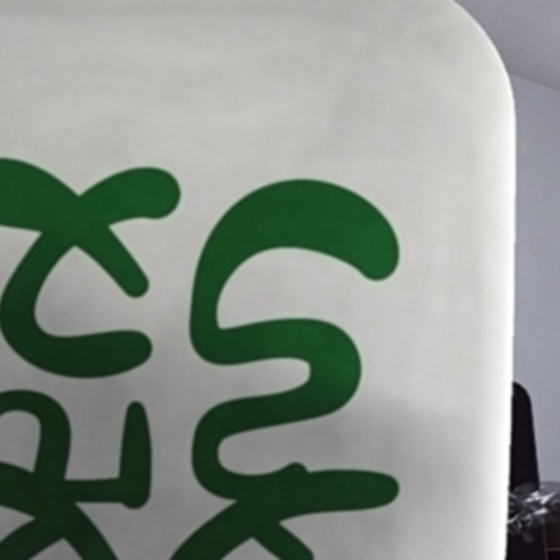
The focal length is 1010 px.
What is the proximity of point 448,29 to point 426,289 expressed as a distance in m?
0.031

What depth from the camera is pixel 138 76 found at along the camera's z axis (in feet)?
0.364

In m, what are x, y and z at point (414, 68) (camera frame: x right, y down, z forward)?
(0.015, -0.024, 0.114)

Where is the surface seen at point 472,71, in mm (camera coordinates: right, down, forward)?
(23, -25, 117)

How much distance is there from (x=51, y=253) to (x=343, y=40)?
1.60 inches

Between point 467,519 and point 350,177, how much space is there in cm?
4.3

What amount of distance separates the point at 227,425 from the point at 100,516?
1.7cm

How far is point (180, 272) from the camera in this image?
111 millimetres

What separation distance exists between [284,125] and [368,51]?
0.013m

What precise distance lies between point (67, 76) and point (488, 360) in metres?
0.059

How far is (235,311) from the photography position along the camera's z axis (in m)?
0.112

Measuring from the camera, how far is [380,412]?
4.57 inches

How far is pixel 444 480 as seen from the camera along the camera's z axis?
0.120 metres

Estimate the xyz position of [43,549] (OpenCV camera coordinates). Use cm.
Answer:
(-2.6, 3.0, 11.4)

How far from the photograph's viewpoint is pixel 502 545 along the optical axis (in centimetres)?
12.8

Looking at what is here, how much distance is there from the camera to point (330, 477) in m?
0.116

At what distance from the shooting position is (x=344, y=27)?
4.49 inches

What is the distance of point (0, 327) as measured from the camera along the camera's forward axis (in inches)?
4.37
